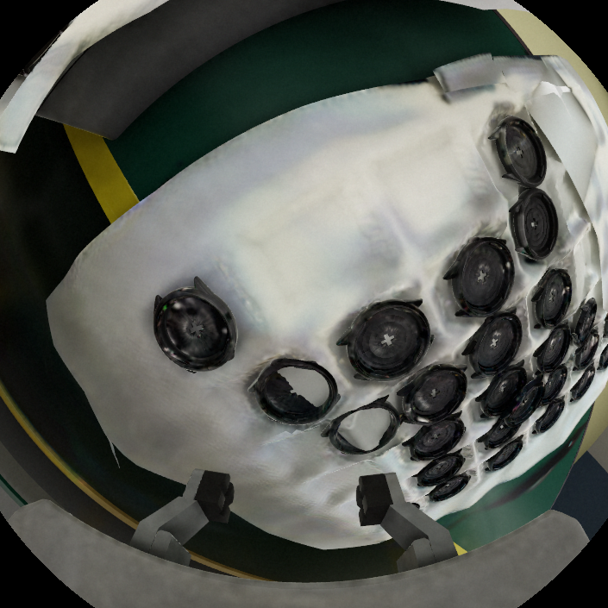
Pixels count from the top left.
Query: Find the gripper displacement, left-right and up-down in the camera view, that aligns it with the surface at (368, 293). (Unit: inches)
Result: Lining the jaws up with the surface at (368, 293) requires a translation of 1.3 inches to the right and 2.7 inches up.
Query: how far to the black component located at (387, 436) from the fingertips
(Unit: inches)
Result: Straight-line range from the fingertips to the black component located at (387, 436): 3.3 inches.
Query: you're the gripper. is the surface at (451, 258) less than 9 inches from your fingertips? (yes/no)
Result: yes
Query: Work out how far the gripper fingertips are from the surface at (310, 423). (Unit: inches)
Result: Measured from the fingertips, the surface at (310, 423) is 2.1 inches away.
Query: How far is the surface at (368, 293) in front of your fingers, counting only the gripper's forward direction, in inches?
Result: Only counting the approach direction, the surface at (368, 293) is forward of the fingertip plane by 1.9 inches.
